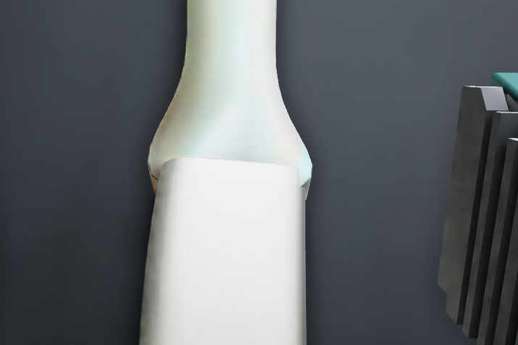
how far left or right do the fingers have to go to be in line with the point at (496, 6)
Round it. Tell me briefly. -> Roughly 0.05 m right for the point at (496, 6).
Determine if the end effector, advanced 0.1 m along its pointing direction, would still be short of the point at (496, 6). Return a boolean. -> false
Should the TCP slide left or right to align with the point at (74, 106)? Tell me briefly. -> Left, as far as I can tell.
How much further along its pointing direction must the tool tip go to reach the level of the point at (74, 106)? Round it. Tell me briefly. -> Estimated 0.04 m.
